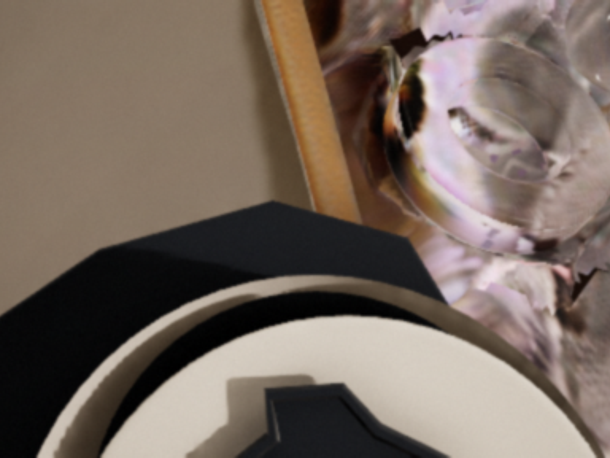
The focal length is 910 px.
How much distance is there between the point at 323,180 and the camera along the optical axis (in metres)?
0.144

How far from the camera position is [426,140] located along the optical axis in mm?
225

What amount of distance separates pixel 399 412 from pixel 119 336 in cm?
4.9

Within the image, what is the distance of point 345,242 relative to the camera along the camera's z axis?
127 millimetres

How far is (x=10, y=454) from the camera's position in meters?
0.124

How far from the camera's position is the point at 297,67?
14.7cm

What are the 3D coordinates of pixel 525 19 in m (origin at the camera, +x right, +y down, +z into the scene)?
(0.064, -0.061, 0.266)

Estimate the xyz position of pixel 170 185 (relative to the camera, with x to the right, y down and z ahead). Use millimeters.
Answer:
(-47, -15, 322)

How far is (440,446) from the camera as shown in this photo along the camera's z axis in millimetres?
92

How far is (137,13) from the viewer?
1.090ft

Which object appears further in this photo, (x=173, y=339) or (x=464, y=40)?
(x=464, y=40)

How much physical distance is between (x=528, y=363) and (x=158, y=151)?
24.5 cm

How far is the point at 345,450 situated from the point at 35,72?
0.274 metres

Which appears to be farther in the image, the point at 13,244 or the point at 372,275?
the point at 13,244

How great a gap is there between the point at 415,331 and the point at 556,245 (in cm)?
15.3

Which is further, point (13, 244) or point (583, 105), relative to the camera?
point (13, 244)

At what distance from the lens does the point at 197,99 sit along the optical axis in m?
0.326
